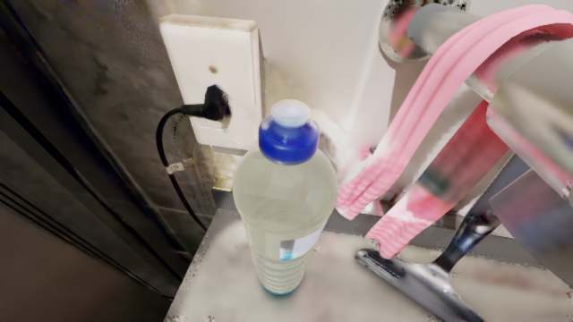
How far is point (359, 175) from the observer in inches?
5.04

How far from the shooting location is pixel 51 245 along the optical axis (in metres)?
0.17

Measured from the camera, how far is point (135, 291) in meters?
0.27

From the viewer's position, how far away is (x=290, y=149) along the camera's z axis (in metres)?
0.08

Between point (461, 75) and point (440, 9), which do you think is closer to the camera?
point (461, 75)

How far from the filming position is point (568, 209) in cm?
6.7

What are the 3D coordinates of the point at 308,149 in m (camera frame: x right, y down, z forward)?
(0.009, -0.005, 0.081)

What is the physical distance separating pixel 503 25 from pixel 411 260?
10.80 inches

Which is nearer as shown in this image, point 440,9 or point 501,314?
point 440,9

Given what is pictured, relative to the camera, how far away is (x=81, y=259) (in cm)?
19.6

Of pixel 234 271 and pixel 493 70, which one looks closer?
pixel 493 70

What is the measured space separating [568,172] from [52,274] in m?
0.32

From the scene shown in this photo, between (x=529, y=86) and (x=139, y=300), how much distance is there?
422 mm

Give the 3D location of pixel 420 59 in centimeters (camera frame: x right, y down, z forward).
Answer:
(10.1, -7.7, 14.7)

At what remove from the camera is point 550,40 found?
55mm

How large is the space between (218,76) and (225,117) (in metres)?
0.04

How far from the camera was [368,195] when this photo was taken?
0.14 metres
